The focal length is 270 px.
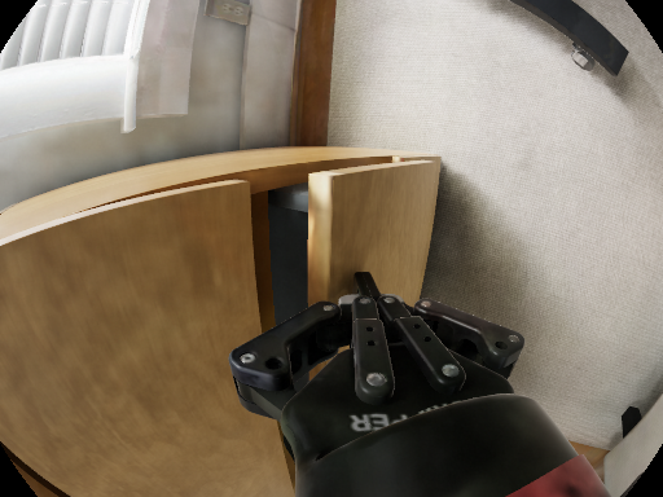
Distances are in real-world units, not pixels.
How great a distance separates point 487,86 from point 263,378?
62.0 centimetres

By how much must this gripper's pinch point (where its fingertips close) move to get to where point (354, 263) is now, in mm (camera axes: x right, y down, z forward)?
(-5, -15, -4)

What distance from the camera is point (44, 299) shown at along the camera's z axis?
64 millimetres

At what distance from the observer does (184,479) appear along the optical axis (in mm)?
143

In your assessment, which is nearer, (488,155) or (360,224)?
(360,224)

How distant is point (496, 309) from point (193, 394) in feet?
2.062

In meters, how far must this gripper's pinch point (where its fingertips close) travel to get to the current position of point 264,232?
0.083

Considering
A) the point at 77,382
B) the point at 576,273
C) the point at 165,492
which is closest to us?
the point at 77,382

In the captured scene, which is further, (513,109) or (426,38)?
(426,38)

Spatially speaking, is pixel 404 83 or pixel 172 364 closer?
pixel 172 364

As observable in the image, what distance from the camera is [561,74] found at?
0.304 m

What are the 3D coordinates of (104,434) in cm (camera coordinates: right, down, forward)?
(-13.6, 11.1, 8.8)

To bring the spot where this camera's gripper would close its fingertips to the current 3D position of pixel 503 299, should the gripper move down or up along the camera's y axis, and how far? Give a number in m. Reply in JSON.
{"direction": "down", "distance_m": 0.095}

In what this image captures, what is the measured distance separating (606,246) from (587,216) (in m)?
0.082

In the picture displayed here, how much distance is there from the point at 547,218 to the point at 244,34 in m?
0.874

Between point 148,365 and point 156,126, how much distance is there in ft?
1.842

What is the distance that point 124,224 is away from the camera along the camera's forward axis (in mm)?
94

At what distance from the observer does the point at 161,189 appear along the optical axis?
0.408 feet

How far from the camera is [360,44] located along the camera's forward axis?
0.551 meters

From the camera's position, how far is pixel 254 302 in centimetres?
17.6

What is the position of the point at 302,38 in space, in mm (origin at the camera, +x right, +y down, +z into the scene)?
(-92, -667, 652)

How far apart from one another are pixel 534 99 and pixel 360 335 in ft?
1.922

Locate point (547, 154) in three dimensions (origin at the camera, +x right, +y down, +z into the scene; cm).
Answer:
(43.3, -18.9, 38.5)

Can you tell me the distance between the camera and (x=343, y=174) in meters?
0.138

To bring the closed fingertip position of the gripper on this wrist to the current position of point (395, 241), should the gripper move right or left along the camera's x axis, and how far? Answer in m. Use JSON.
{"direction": "right", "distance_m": 0.036}

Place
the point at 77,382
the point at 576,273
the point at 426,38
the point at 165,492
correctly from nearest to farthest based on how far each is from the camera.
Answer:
the point at 77,382 < the point at 165,492 < the point at 576,273 < the point at 426,38

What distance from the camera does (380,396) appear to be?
2.66 inches
